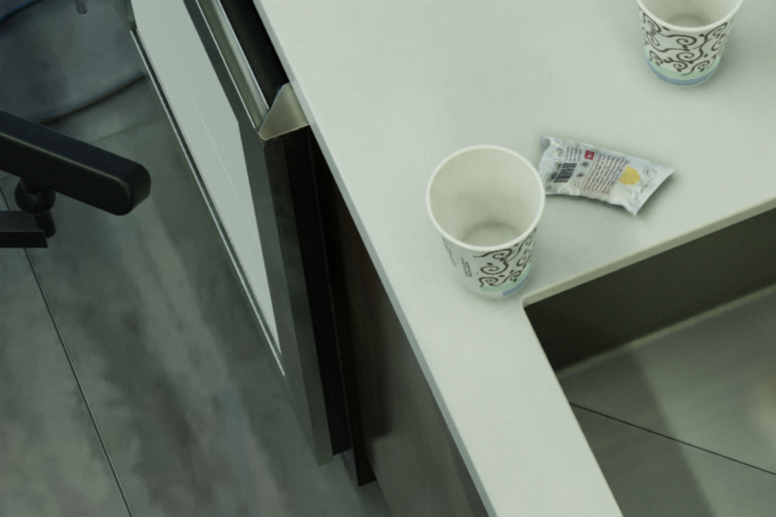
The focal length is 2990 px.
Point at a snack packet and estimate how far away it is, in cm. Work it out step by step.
Pixel: (578, 162)
Edges: (539, 161), (653, 191)
Span in the image = sqrt((653 - 539)^2 + (191 - 161)^2) = 118 px
Actual span: about 9.4 cm
Depth = focal length * actual span / span in the image = 2990 * 9.4 / 118 = 238.2 cm
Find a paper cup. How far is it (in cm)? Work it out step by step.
Pixel: (478, 229)
Edges: (443, 241), (545, 194)
Span in the image = sqrt((545 - 443)^2 + (241 - 194)^2) = 112 px
Actual span: about 8.4 cm
Depth = focal length * actual span / span in the image = 2990 * 8.4 / 112 = 224.2 cm
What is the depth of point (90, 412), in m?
3.223
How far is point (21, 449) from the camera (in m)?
3.206
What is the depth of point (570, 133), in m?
2.381
